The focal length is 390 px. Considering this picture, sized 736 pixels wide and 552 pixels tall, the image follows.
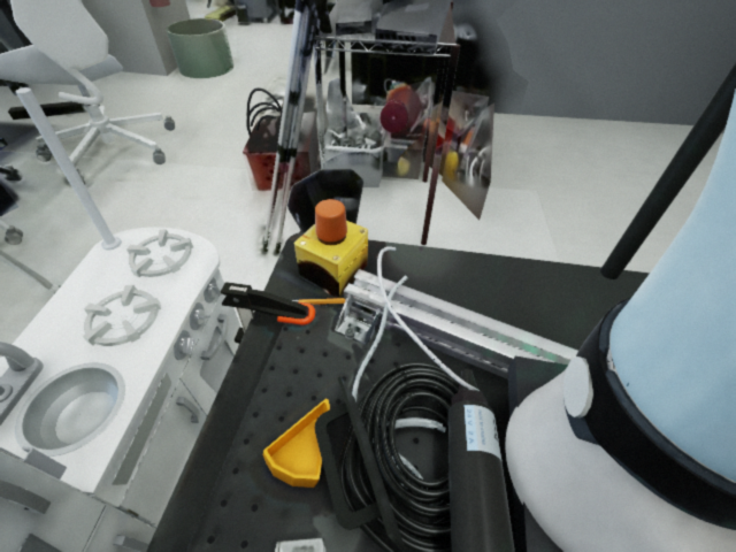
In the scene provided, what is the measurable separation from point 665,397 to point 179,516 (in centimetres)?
36.5

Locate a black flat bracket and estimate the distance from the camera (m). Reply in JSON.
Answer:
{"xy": [338, 498], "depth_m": 0.308}

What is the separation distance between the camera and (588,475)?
0.743ft

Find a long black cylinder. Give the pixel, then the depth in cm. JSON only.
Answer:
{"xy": [473, 528], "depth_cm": 25.4}

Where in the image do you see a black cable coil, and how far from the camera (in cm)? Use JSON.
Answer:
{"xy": [427, 375], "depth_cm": 38.4}

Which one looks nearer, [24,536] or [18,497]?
[18,497]

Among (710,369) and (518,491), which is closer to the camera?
(710,369)

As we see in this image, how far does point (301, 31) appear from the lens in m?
1.04

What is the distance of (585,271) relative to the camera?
54.1cm

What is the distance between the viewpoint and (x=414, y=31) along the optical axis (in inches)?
39.62

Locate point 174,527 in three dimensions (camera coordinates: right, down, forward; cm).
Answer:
(-16.2, 21.0, 32.7)

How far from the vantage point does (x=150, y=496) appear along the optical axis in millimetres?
737

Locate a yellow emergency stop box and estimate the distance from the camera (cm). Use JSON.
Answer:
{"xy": [319, 263], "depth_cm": 47.3}

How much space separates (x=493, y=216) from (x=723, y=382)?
1.67 meters

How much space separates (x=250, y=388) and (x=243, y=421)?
0.04m

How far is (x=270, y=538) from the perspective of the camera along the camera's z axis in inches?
12.28

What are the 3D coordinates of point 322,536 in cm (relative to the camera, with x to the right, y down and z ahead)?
(-3.6, 20.9, 31.3)

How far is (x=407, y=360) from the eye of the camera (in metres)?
0.42

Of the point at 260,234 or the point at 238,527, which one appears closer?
the point at 238,527

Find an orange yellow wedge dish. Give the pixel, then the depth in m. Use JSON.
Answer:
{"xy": [304, 455], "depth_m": 0.349}

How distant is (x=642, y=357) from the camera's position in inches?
7.06

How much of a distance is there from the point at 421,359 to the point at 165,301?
24.76 inches

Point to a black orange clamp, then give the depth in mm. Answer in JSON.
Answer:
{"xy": [239, 298], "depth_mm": 440}
